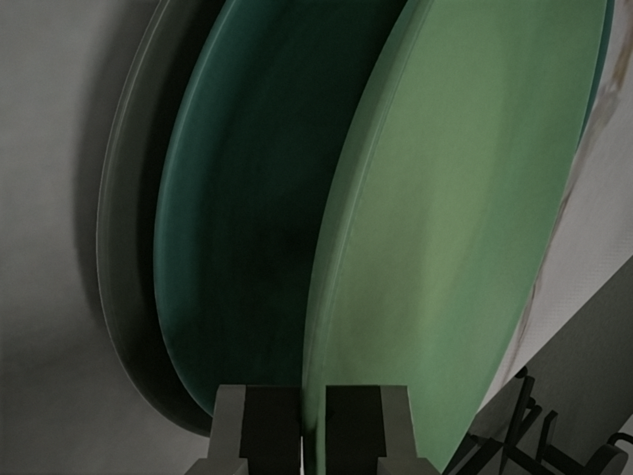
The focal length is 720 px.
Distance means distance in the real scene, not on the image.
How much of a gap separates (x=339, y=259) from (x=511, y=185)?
154 millimetres

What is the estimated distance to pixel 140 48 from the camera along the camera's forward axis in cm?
12.7

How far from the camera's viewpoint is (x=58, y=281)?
16.3cm

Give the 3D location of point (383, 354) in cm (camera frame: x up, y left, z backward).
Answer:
(-3.2, -1.8, -19.6)

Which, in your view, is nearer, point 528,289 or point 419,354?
point 419,354

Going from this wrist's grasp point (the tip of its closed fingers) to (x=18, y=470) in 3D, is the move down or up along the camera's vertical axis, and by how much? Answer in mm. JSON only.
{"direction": "down", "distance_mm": 28}

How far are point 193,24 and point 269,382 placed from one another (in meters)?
0.105

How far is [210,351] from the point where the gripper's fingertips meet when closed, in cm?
5.0

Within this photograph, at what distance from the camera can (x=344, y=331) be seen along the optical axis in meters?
0.166

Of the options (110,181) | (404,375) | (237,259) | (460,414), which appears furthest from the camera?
(460,414)

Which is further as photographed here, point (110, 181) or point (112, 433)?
point (112, 433)

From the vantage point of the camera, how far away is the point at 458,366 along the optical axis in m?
0.242

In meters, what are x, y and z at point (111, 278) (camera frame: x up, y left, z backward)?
(-0.008, 0.041, -0.144)

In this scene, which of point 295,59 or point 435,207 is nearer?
point 295,59

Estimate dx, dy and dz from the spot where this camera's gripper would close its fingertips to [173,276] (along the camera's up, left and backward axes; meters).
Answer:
(0.023, 0.029, -0.017)

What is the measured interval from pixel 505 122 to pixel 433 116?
0.211 ft

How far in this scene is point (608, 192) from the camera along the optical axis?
0.408m

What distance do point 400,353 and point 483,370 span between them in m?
0.055

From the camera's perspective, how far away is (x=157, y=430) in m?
0.212

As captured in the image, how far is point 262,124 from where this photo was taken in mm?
169

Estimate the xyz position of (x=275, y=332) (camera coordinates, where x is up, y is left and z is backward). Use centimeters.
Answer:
(-2.7, 1.2, -20.6)

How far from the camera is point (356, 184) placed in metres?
0.106

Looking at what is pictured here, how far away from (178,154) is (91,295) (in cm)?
5.6

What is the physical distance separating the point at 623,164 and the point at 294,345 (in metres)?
0.273

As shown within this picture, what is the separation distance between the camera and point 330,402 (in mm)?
122

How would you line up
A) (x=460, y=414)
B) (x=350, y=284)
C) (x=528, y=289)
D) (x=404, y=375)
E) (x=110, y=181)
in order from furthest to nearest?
1. (x=528, y=289)
2. (x=460, y=414)
3. (x=404, y=375)
4. (x=350, y=284)
5. (x=110, y=181)

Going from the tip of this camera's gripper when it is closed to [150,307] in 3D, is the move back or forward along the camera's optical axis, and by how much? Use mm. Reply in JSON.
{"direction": "forward", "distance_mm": 32}
